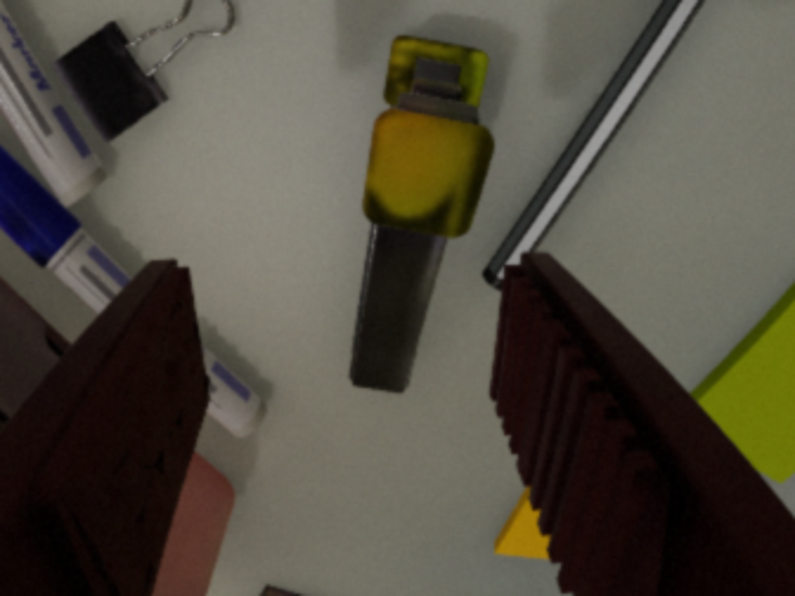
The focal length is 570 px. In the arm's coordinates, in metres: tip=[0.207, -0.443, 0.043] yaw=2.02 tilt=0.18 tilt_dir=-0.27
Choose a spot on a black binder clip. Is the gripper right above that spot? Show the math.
Black binder clip: at (102, 88)
Going straight down, the gripper lands at: (372, 216)
Offset right in the picture ≈ -0.069 m
Offset up in the picture ≈ 0.023 m
Picture right, in the arm's axes = (cos(yaw), sin(yaw)) = (cos(2.02), sin(2.02)) = (-0.434, 0.901)
Picture up, in the arm's axes = (-sin(yaw), cos(yaw)) = (-0.901, -0.434)
Move = offset right × picture right + offset up × picture up = -0.069 × (-0.434, 0.901) + 0.023 × (-0.901, -0.434) = (0.009, -0.072) m
Target = tip + move = (0.207, -0.443) + (0.009, -0.072) = (0.216, -0.515) m
Distance to move = √(0.009² + (-0.072)²) = 0.073 m
Lined up (within 0.02 m)? 0.073 ≥ 0.02, so no
